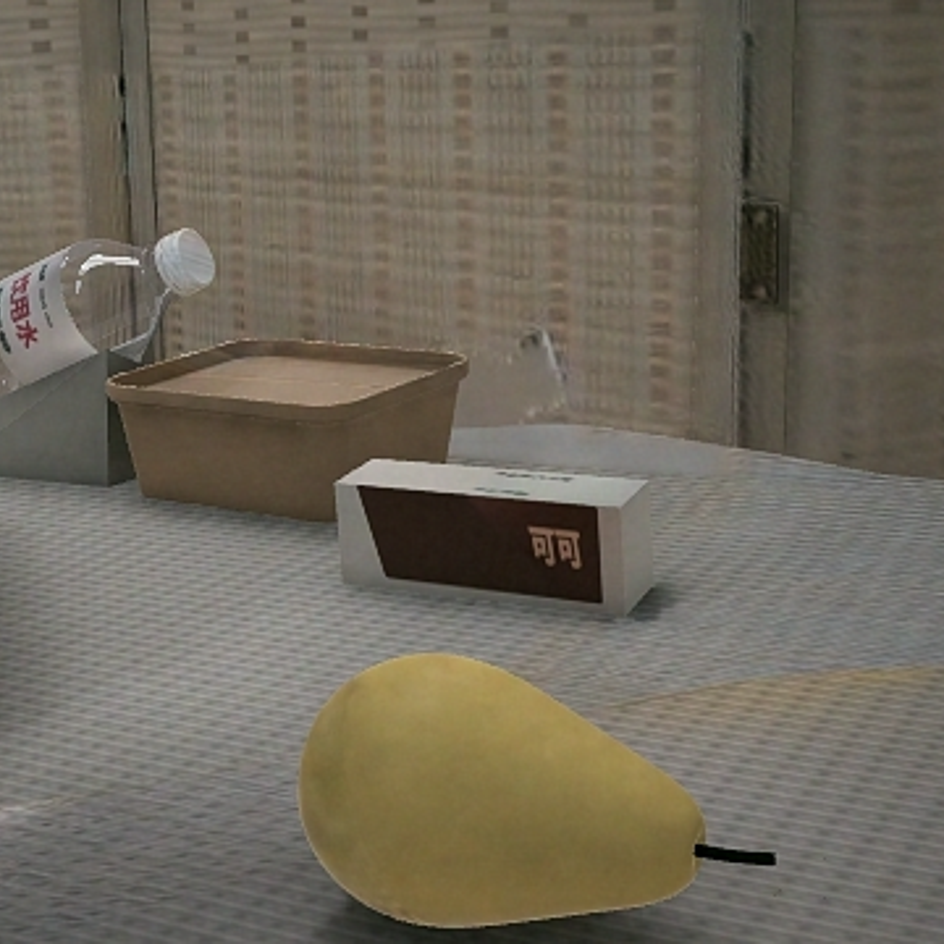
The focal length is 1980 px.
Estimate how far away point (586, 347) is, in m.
1.081
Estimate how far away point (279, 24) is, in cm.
123.9
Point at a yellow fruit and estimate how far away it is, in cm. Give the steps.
Pixel: (468, 743)
Edge pixels: (454, 927), (590, 723)
Apparent size = sqrt((590 - 454)^2 + (927 - 723)^2) = 245 px
Actual size ≈ 5.7 cm
Depth = focal length * actual size / apparent size = 1980 * 5.7 / 245 = 46.1 cm
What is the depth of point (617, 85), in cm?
102.8
